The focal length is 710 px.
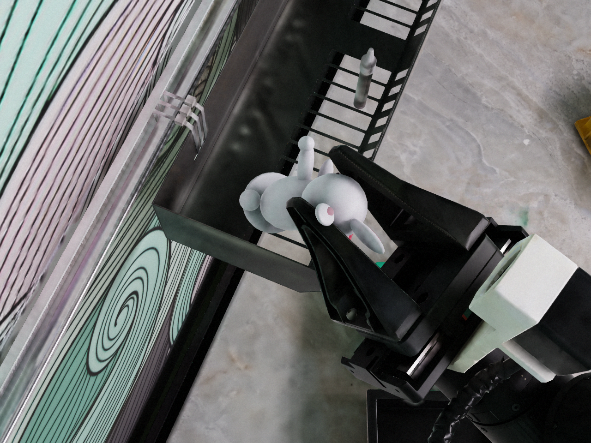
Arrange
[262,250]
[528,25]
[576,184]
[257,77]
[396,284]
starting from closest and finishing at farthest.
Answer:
[396,284]
[262,250]
[257,77]
[576,184]
[528,25]

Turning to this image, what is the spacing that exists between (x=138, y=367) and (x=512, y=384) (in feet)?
1.484

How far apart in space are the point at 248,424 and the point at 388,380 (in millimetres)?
455

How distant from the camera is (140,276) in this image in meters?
0.615

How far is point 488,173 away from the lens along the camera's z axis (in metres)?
0.853

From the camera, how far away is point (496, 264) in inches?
13.21

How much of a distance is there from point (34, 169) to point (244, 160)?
0.578 ft

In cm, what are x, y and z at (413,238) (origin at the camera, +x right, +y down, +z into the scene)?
(6.0, 0.9, 36.2)

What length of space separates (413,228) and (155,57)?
204mm

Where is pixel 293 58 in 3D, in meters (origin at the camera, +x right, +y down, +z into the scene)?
(-0.002, -0.121, 0.528)

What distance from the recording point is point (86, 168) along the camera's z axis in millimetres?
413

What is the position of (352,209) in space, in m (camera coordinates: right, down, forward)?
(0.027, -0.006, 0.334)

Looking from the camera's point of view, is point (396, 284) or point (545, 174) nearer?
point (396, 284)

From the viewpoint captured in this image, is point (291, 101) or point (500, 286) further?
point (291, 101)

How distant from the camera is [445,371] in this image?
1.142ft

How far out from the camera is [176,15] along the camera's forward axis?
455mm

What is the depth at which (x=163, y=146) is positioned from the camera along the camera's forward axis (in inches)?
17.70

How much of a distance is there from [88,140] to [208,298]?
1.188m

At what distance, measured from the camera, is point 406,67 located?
51.6 centimetres

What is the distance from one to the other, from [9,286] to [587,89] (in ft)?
2.496

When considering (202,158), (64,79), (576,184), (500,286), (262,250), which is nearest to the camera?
(500,286)

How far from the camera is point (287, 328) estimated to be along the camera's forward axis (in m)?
0.786
